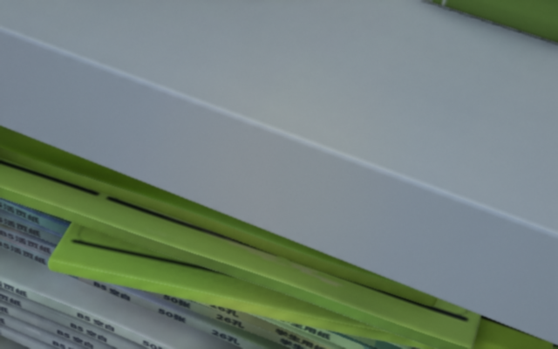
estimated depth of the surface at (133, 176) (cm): 18.0
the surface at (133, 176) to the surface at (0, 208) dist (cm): 16.3
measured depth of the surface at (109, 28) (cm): 17.7
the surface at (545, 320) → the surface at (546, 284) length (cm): 0.9
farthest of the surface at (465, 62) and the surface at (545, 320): surface at (465, 62)
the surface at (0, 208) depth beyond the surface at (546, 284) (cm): 16.8
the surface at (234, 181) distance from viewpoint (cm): 17.0
